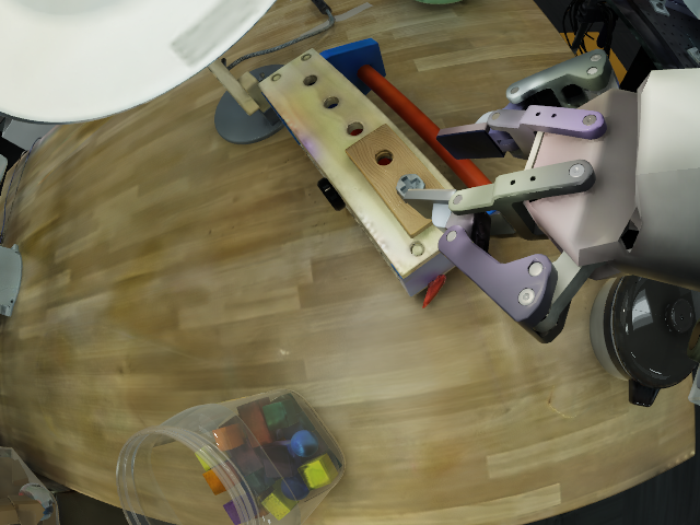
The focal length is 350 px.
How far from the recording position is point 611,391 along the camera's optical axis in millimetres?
272

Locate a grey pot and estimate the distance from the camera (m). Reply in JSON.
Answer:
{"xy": [601, 331], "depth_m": 0.263}

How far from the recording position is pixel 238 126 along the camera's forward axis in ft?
1.486

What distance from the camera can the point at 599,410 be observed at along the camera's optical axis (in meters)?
0.271

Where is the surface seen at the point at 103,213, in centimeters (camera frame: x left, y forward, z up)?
(44.1, 50.6, 8.7)

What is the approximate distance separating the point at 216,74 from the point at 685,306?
538 millimetres

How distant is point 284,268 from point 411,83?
0.289 meters

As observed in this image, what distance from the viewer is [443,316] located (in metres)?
0.337

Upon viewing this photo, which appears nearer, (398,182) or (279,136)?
(398,182)

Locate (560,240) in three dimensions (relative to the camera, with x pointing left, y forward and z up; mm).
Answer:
(-73, 105, 8)

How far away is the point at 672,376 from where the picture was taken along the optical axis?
19.8cm

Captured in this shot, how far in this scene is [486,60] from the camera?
1.295 feet

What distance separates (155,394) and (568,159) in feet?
1.642

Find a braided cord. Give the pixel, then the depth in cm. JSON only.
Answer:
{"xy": [278, 48], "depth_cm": 43.2}

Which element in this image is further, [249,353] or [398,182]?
[249,353]

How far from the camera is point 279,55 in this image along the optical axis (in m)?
0.485

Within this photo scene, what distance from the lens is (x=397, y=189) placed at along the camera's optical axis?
230 mm

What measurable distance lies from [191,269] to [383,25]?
46.0cm
